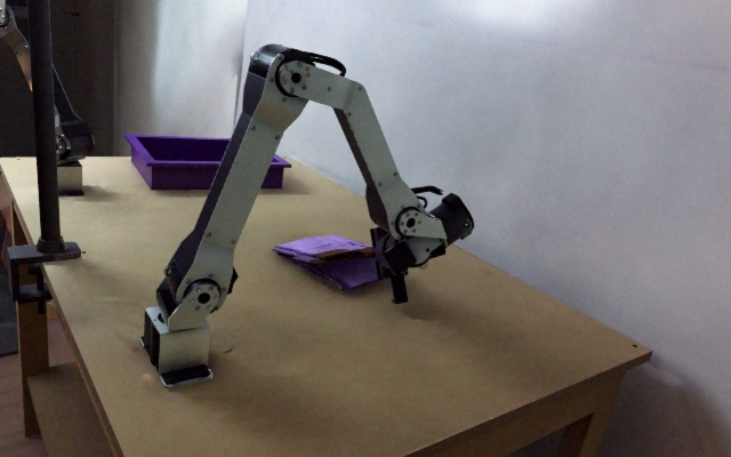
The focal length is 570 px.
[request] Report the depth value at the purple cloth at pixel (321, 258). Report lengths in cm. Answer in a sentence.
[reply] That's 95.1 centimetres.
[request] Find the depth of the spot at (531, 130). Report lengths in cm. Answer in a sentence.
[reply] That's 109.8 centimetres.
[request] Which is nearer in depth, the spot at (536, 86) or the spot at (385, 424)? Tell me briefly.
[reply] The spot at (385, 424), I think.
